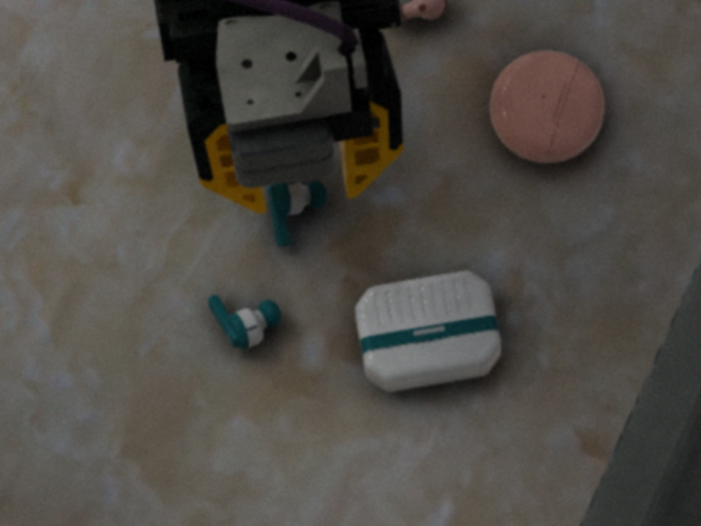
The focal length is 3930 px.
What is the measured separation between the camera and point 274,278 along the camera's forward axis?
1751mm

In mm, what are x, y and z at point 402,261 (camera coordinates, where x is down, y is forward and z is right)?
(-1, 1752, 23)

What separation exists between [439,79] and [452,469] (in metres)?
0.18

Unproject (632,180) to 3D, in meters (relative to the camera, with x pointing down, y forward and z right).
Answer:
(-0.037, 1.762, 0.127)

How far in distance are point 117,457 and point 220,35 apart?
0.679 feet

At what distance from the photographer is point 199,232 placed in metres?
1.76

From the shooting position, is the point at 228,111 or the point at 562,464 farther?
the point at 562,464

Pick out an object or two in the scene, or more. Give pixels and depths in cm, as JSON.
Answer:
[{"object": "white charging case", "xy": [425, 314], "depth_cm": 172.2}, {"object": "pink charging case", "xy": [541, 90], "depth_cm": 175.3}]

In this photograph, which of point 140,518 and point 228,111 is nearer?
point 228,111

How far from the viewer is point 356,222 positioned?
1.76 m

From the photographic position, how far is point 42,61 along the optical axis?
70.39 inches

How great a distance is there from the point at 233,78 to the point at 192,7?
7.3 centimetres

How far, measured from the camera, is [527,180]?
1.76 meters

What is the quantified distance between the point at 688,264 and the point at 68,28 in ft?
0.99

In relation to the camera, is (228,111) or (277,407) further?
(277,407)

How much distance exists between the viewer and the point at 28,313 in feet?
5.74

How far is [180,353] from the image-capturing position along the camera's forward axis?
5.711ft

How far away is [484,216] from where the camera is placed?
1.76 m
